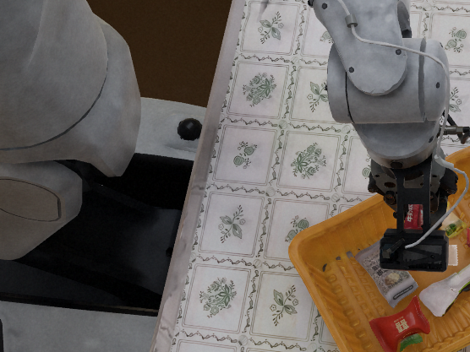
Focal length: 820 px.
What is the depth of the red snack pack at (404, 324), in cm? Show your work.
Actual size ~ 6.3 cm
Opposite edges: (377, 340), (423, 314)
Apparent size = sqrt((423 - 377)**2 + (340 - 314)**2) = 53 px
Distance = focal length * actual size / apparent size = 820 * 6.3 / 53 = 97.5 cm
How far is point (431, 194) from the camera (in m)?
0.882
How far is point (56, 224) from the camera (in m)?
1.200
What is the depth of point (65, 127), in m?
0.965
